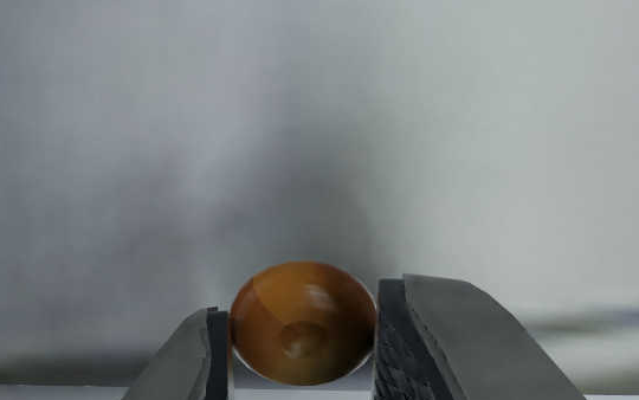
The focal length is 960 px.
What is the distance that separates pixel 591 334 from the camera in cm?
16.4

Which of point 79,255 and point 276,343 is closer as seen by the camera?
point 276,343

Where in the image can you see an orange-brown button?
(291, 317)

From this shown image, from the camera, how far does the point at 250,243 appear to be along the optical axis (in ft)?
0.51

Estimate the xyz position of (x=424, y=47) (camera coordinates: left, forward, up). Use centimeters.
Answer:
(-1.6, 14.2, 2.3)

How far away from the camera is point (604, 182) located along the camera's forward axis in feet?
0.50

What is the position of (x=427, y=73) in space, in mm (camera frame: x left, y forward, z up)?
(-16, 143, 19)

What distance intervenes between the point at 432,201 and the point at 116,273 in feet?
0.17

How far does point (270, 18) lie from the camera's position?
0.458 ft

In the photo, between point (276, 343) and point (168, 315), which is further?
point (168, 315)

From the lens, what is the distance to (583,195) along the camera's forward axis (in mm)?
153

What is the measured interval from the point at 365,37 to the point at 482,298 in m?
0.06

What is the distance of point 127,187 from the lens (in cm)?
15.1

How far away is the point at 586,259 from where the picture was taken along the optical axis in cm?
15.8

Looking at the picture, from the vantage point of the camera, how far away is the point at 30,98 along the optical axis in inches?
5.69

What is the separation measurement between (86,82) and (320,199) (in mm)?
40

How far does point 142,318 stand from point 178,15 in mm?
53
